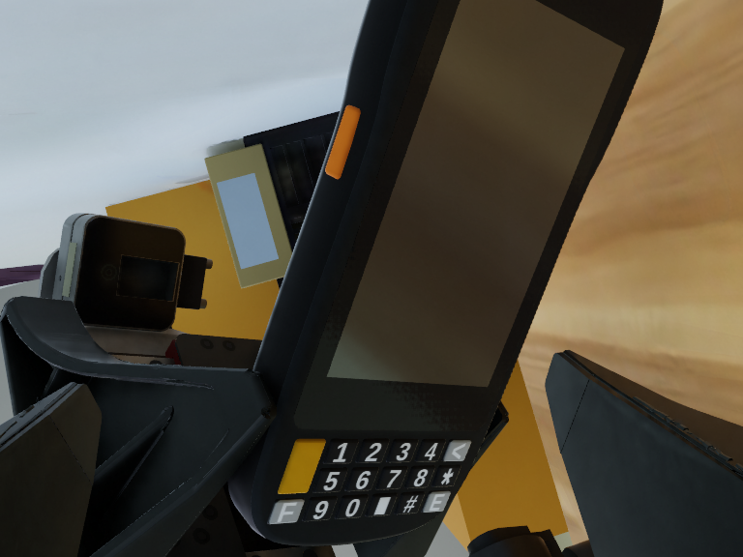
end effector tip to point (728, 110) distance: 0.28 metres
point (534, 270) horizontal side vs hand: right
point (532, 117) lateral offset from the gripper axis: right 0.05 metres
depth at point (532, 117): 0.18 metres
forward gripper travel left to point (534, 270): 0.04 metres
